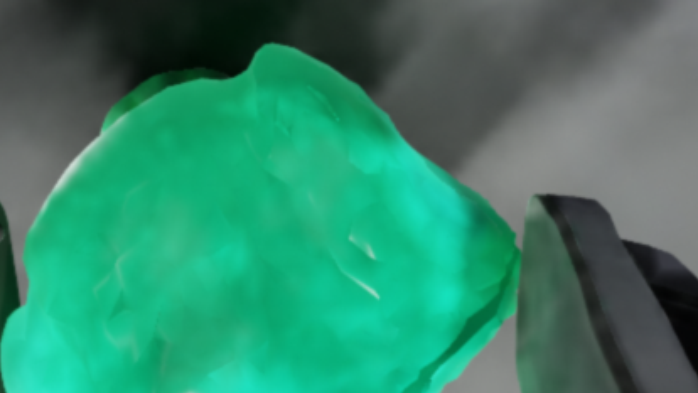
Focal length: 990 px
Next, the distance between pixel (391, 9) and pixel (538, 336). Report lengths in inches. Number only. 2.1
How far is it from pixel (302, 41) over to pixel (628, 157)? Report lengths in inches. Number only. 1.9
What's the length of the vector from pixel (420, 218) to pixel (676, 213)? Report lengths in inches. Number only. 2.4
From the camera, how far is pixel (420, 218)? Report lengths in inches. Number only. 3.9
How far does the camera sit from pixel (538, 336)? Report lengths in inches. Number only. 3.7
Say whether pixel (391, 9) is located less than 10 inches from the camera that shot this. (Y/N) Y
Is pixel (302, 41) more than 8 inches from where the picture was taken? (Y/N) N
